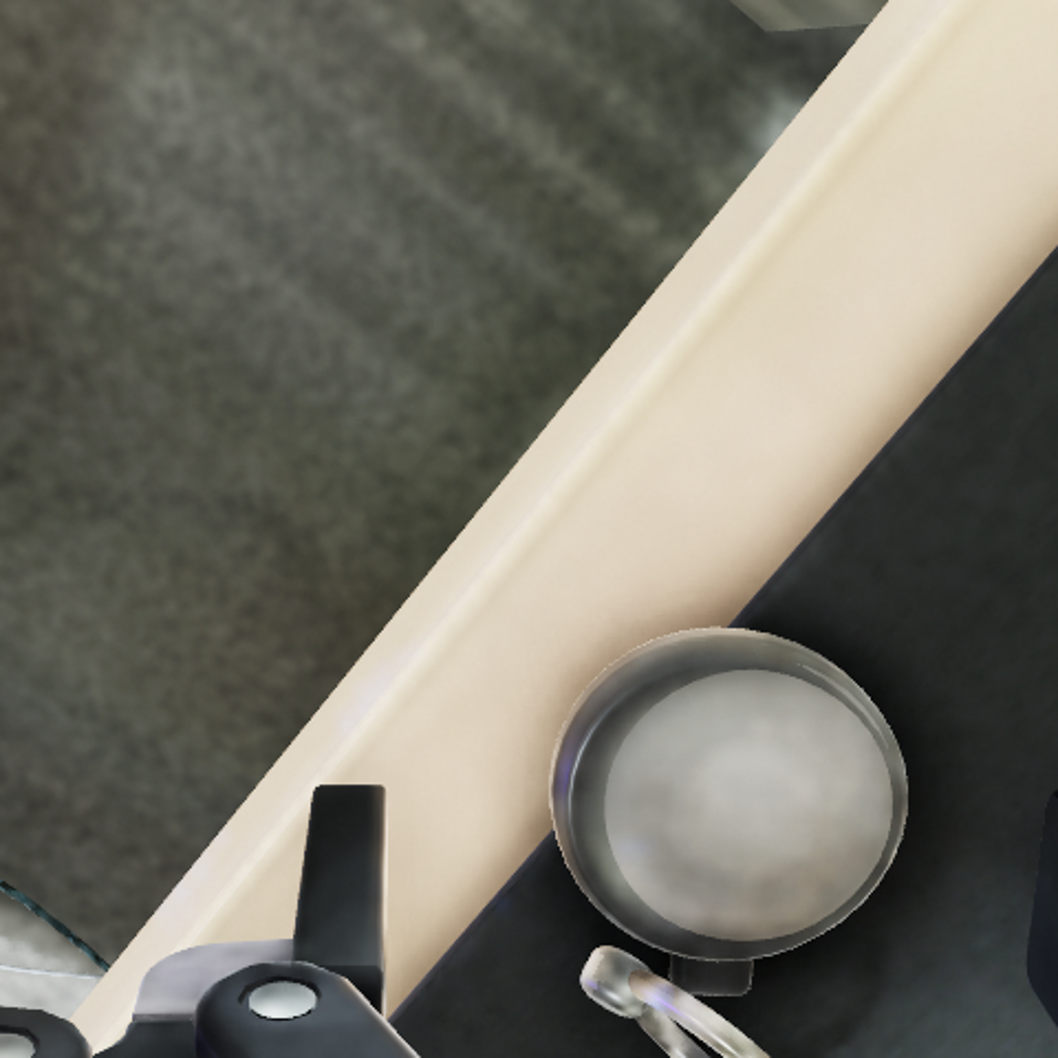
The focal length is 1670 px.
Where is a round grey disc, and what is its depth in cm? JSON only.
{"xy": [693, 854], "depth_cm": 17.6}
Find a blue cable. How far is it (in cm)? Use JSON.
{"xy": [12, 891], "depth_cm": 83.6}
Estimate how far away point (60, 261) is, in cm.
91.9
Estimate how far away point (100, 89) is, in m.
0.894
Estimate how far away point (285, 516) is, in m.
0.959
